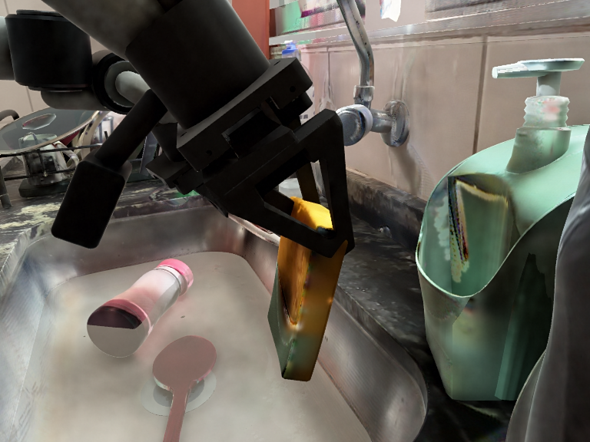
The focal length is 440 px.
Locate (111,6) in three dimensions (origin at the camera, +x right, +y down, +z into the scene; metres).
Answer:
(-0.077, -0.090, 0.186)

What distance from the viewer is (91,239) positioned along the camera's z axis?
218mm

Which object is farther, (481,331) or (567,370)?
(481,331)

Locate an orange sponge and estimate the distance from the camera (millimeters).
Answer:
[300, 299], 246 millimeters

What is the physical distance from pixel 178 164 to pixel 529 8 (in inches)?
13.90

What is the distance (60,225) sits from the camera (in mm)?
213

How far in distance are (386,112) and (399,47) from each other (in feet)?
0.24

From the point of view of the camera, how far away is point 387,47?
516 mm

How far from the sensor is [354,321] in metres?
0.41

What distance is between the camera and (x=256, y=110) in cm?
28.0

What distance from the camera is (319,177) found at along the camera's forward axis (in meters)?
0.70

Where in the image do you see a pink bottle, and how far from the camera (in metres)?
(144, 299), 0.576 metres

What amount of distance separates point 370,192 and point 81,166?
1.313 ft

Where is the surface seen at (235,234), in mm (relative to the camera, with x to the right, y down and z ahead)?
(-98, 22, 728)

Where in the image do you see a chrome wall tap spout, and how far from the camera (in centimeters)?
(349, 16), 44.2 centimeters

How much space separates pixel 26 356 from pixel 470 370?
460 millimetres

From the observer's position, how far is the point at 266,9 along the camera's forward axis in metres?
0.83

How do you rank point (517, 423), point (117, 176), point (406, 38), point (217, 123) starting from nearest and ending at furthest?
point (517, 423), point (217, 123), point (117, 176), point (406, 38)

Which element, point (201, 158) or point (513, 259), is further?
point (513, 259)

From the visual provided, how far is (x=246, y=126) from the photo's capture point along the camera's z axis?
0.27 m
